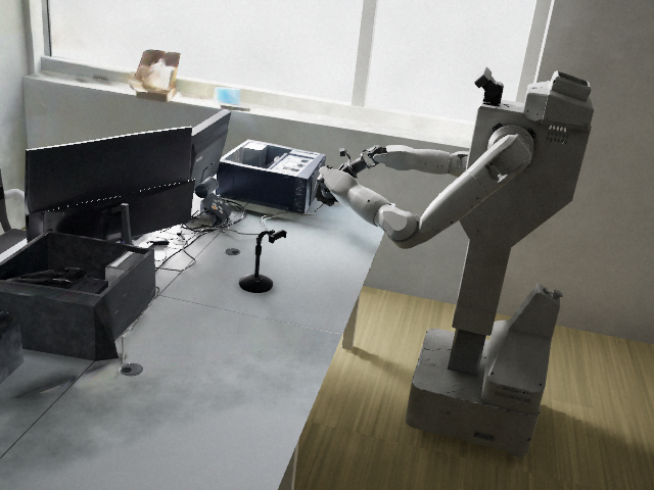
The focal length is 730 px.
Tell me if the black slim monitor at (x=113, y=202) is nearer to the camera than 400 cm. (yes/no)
yes
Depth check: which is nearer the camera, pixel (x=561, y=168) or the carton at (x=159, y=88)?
pixel (x=561, y=168)
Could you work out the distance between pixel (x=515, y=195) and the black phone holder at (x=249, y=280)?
100 cm
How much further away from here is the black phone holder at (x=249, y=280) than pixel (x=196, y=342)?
32 cm
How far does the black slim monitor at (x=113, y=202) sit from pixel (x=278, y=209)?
84 cm
